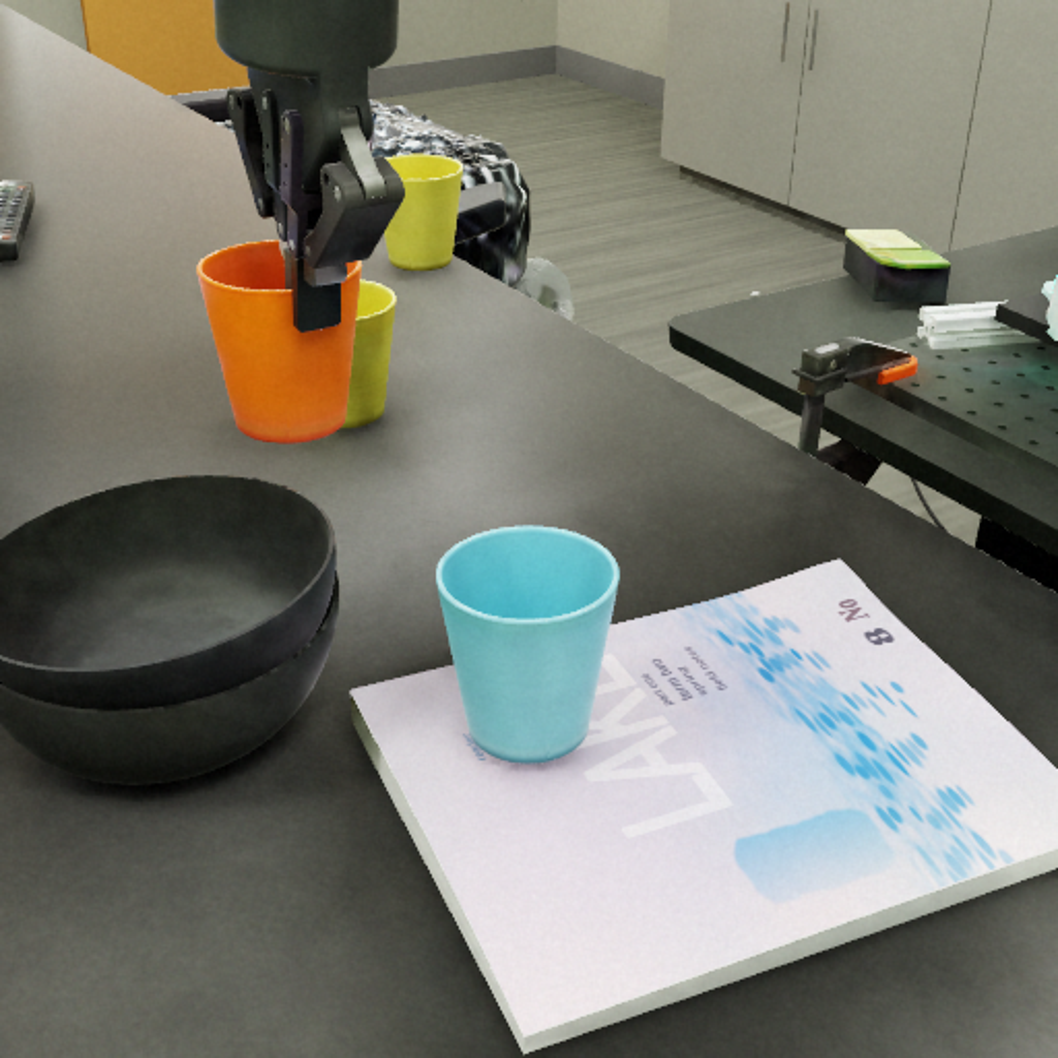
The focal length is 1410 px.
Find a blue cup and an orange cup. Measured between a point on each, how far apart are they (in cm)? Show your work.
Blue cup: at (546, 623), depth ≈ 56.7 cm
Orange cup: at (288, 368), depth ≈ 66.5 cm
Gap in the image plane ≈ 16.6 cm
Depth gap = 66.5 - 56.7 = 9.8 cm
Distance = √(gap in the image plane² + depth gap²) = √(16.6² + 9.8²) = 19.3 cm
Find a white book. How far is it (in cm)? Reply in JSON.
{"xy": [685, 842], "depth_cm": 58.7}
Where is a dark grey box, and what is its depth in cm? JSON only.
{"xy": [922, 279], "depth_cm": 110.6}
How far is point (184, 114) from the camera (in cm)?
167.7
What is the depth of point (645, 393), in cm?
101.1
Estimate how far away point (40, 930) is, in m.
0.564
